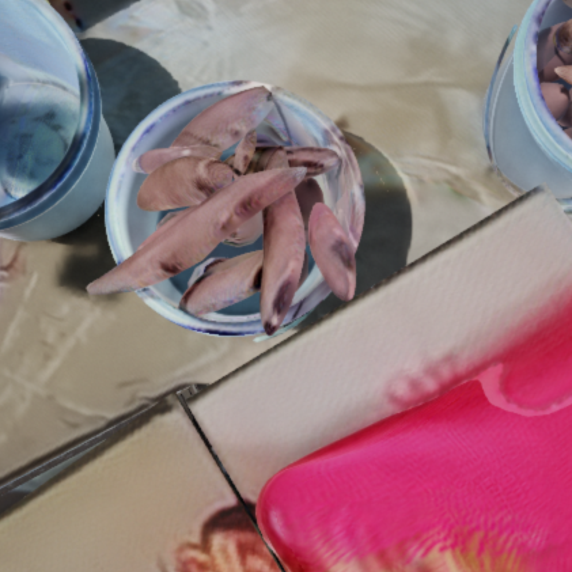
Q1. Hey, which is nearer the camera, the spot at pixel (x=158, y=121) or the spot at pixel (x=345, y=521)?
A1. The spot at pixel (x=345, y=521)

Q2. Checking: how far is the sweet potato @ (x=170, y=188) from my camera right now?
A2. About 622mm

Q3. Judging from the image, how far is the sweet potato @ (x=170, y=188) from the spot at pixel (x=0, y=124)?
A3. About 327mm

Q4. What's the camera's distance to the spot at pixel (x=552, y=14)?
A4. About 761mm

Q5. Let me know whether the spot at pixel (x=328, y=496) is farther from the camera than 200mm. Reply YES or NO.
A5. YES

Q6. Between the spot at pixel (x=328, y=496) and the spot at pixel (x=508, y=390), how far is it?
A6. About 166mm

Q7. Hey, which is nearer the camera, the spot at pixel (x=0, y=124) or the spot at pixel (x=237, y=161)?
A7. The spot at pixel (x=237, y=161)

